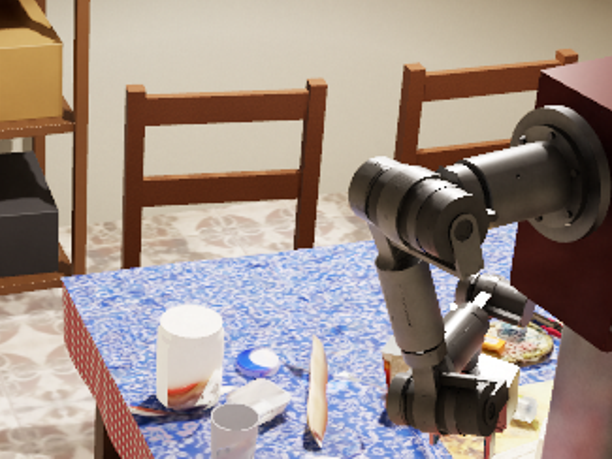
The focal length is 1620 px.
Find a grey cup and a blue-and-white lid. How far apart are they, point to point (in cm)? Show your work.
Grey cup: at (236, 416), depth: about 242.5 cm
Blue-and-white lid: at (260, 364), depth: about 265.4 cm
Offset across the image: about 5.8 cm
Depth offset = 265.4 - 242.5 = 22.9 cm
Distance = sqrt(offset across the image^2 + depth offset^2) = sqrt(5.8^2 + 22.9^2) = 23.6 cm
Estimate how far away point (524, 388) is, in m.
2.67
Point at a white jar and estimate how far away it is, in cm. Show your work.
Location: (189, 388)
Opposite edges: (190, 304), (190, 411)
Span in pixels = 411 - 304 = 107 px
Physical span: about 16.7 cm
Depth = focal length * physical span / span in pixels = 1620 * 16.7 / 107 = 252.8 cm
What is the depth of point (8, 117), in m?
3.78
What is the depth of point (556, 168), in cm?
178.7
